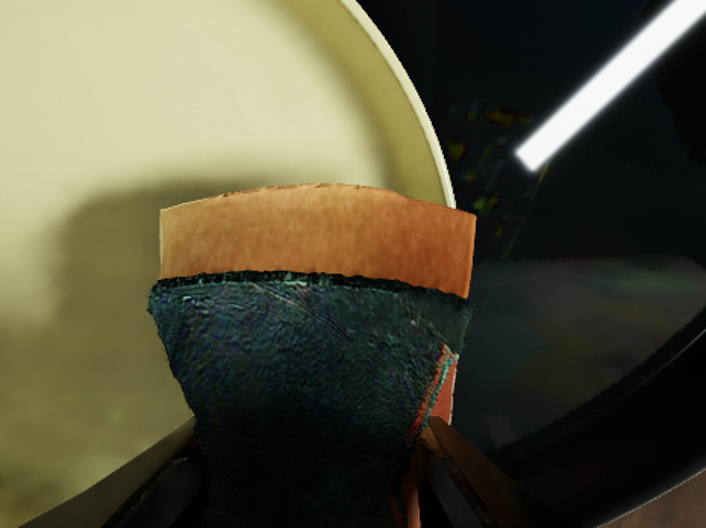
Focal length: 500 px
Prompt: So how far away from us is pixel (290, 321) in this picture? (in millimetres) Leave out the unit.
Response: 78

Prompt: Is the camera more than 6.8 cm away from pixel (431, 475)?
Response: yes

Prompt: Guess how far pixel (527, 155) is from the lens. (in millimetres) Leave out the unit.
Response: 136

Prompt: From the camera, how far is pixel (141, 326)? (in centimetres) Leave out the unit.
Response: 14.0

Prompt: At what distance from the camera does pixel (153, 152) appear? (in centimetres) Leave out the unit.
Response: 12.4

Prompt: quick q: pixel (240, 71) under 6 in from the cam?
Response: yes

